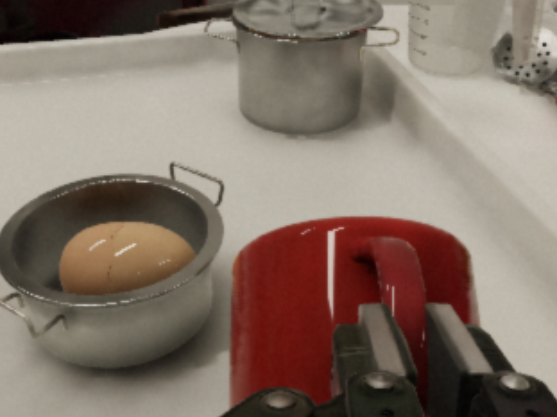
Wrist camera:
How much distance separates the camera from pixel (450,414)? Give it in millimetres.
It's roughly 137 millimetres from the lens.

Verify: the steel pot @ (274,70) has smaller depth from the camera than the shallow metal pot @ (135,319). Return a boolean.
False

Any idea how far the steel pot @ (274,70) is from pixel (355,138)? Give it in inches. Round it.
About 3 inches apart.

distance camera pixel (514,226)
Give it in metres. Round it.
The camera is 0.37 metres from pixel (514,226).

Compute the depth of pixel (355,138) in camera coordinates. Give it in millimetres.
Around 479 millimetres.

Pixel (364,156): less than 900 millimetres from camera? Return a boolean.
True

